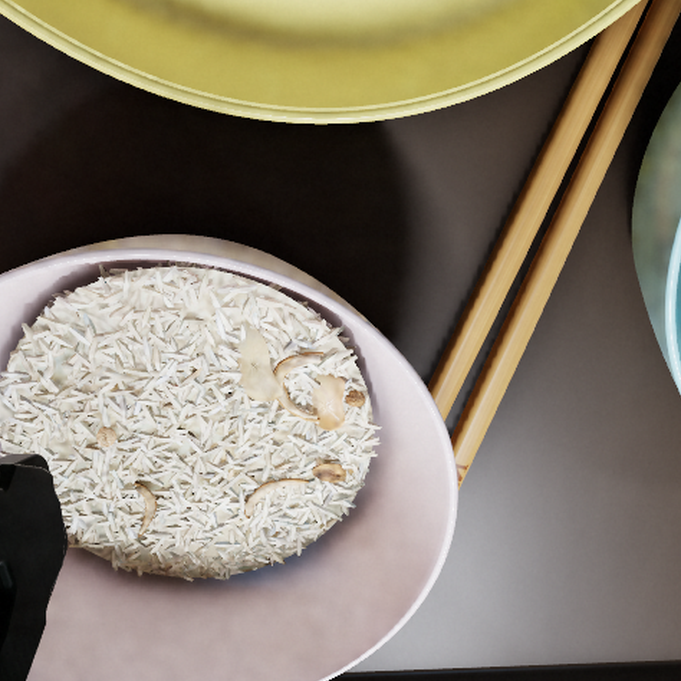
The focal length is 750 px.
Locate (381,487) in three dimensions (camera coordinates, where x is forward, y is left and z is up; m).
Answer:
(0.193, -0.011, -0.039)

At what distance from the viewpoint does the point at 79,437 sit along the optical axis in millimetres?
182

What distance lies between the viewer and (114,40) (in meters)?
0.145

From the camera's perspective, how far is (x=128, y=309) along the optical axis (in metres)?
0.169

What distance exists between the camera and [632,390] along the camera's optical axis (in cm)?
20.7

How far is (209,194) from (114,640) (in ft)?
0.371

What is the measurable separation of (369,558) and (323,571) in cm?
1.7

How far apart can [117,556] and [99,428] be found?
0.132 ft

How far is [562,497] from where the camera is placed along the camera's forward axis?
22.1 centimetres

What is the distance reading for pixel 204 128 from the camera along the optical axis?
6.70 inches

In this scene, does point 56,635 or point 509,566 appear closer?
point 56,635

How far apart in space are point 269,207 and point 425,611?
139mm

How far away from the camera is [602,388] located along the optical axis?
206 mm

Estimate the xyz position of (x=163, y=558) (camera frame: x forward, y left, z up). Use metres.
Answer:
(0.198, 0.047, -0.058)

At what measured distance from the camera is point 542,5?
0.153m

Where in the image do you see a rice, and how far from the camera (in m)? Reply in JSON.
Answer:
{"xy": [243, 460], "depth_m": 0.188}

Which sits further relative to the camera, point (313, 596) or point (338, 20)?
point (313, 596)

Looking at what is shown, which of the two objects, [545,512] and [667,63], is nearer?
[667,63]
